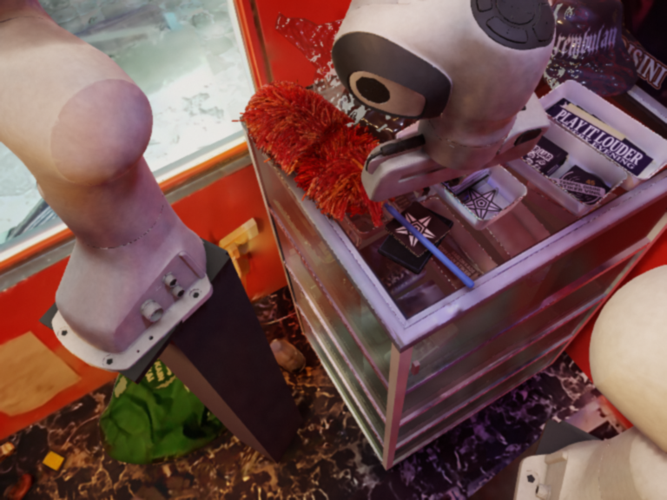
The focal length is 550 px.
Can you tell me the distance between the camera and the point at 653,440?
30.9cm

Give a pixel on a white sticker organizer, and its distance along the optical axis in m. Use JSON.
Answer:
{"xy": [598, 168], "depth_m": 0.778}

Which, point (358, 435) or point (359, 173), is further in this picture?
point (358, 435)

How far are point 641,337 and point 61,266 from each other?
1.269 m

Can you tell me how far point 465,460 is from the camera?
1537mm

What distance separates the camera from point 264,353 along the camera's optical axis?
108.4 centimetres

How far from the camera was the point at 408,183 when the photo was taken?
0.603 metres

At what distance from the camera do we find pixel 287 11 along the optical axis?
110.1 centimetres

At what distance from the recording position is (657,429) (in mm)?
297

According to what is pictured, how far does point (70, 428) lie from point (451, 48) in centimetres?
166.8

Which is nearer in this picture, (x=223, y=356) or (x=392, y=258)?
(x=392, y=258)

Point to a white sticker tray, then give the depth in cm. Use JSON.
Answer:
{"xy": [657, 149], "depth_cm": 78.7}

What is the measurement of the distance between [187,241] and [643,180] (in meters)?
0.616

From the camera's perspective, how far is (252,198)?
1466mm

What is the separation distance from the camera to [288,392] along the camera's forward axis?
135.5cm

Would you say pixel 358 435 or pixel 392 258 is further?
pixel 358 435

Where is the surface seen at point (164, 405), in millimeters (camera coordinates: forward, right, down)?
(1582, -489, 452)

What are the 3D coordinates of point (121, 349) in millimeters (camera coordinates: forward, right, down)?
(684, -266, 124)

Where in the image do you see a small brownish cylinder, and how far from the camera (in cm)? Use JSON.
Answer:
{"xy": [287, 358], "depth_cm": 165.1}

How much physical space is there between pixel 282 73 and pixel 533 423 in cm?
118.7
